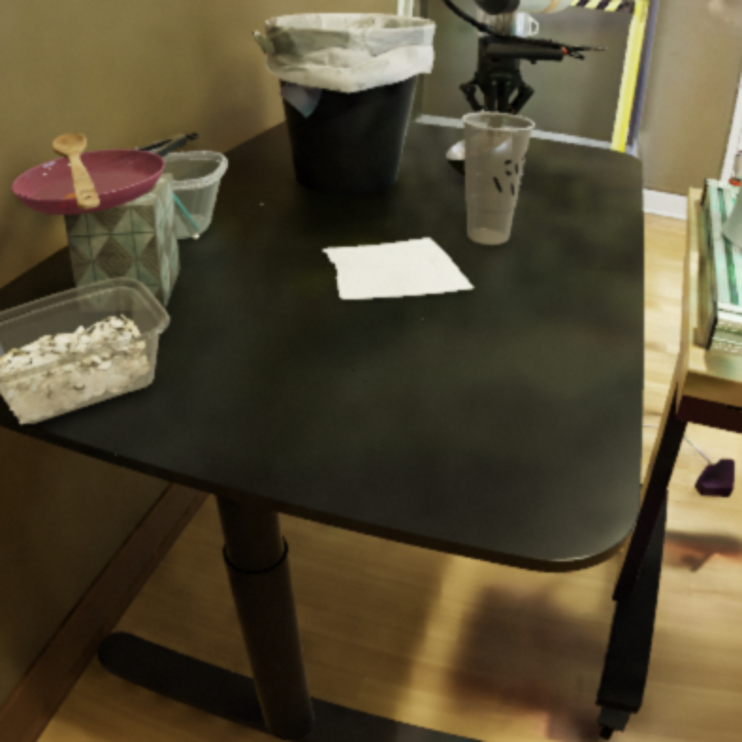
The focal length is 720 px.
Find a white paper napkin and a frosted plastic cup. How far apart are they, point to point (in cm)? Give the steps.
White paper napkin: pixel (377, 275), depth ≈ 89.9 cm
Frosted plastic cup: pixel (494, 157), depth ≈ 92.5 cm
Difference in the image plane ≈ 21.7 cm
Depth difference = 92.5 - 89.9 = 2.6 cm
Total distance = sqrt(difference in the image plane^2 + depth difference^2) = sqrt(21.7^2 + 2.6^2) = 21.9 cm
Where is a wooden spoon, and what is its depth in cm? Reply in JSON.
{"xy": [85, 191], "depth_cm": 66.9}
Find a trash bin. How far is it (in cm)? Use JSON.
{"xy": [358, 98], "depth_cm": 105.0}
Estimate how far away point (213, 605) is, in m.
1.250
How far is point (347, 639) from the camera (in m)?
1.221
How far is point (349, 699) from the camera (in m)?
1.111
